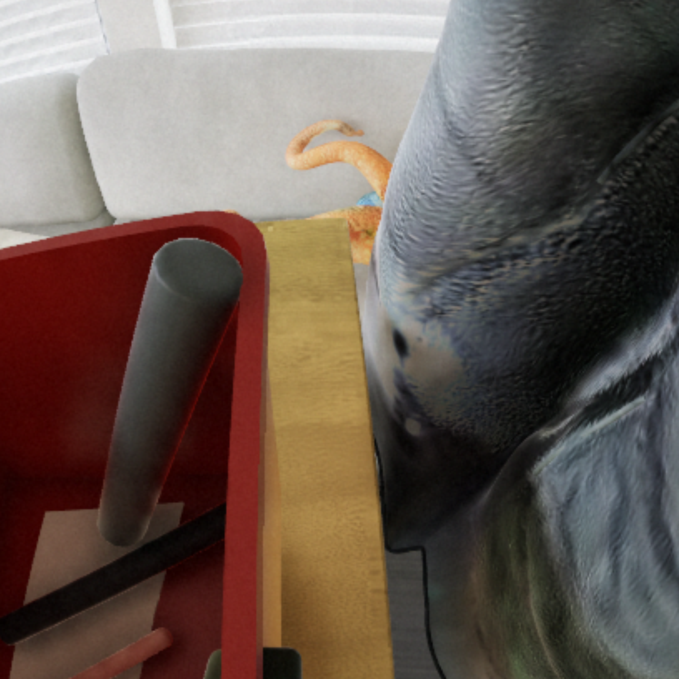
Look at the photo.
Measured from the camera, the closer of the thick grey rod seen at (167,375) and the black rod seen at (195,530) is the thick grey rod.
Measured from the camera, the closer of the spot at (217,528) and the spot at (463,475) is the spot at (217,528).
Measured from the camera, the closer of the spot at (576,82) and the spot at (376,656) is the spot at (576,82).
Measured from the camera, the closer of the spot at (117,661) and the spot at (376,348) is the spot at (117,661).
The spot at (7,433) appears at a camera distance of 144 millimeters.
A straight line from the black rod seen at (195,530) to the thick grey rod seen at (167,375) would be 70 millimeters long.
